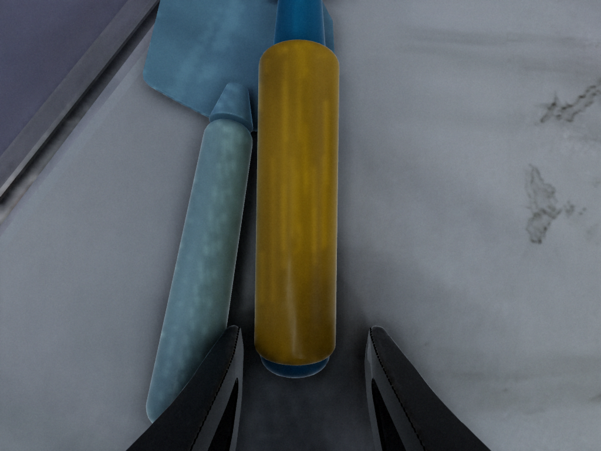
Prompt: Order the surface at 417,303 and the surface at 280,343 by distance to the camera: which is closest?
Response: the surface at 280,343

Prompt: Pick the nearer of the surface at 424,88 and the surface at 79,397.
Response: the surface at 79,397

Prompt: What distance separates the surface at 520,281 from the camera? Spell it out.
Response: one hundred nine millimetres

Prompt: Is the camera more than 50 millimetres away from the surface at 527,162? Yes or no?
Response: yes

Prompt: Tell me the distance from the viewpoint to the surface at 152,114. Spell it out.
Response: one hundred twenty millimetres

